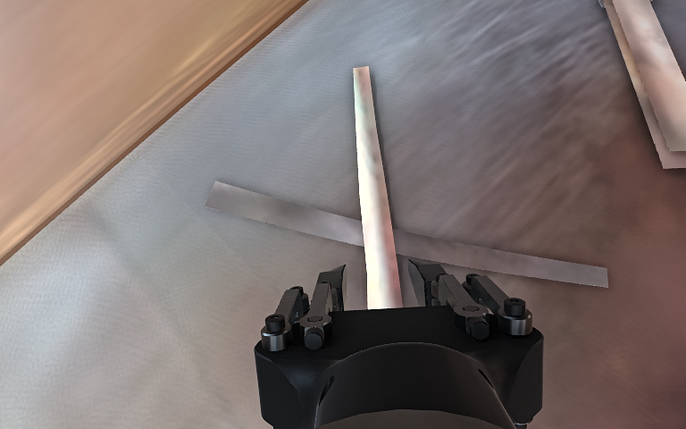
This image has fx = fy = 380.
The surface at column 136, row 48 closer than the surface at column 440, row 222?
no

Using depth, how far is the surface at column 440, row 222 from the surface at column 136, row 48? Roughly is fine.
30 centimetres

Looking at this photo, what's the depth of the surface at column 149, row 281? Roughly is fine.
26 centimetres

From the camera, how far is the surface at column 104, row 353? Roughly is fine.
24 centimetres

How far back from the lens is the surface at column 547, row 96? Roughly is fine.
28 centimetres

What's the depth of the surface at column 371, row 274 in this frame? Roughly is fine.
24 centimetres

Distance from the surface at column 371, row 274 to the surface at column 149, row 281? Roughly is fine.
15 centimetres

